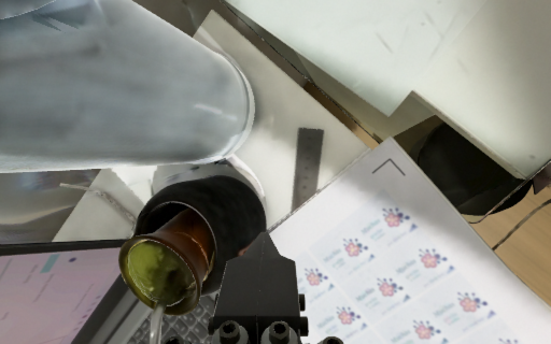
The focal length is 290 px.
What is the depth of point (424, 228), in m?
0.27
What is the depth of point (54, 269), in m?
0.25
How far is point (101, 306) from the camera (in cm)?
33.4
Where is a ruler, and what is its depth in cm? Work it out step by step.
Pixel: (312, 144)
Edges: (303, 205), (311, 129)
Span in the image = sqrt((311 - 303)**2 + (205 - 129)**2) = 76 px
True span ~ 7.8 cm
Depth = focal length * true span / span in the image = 290 * 7.8 / 76 = 29.8 cm
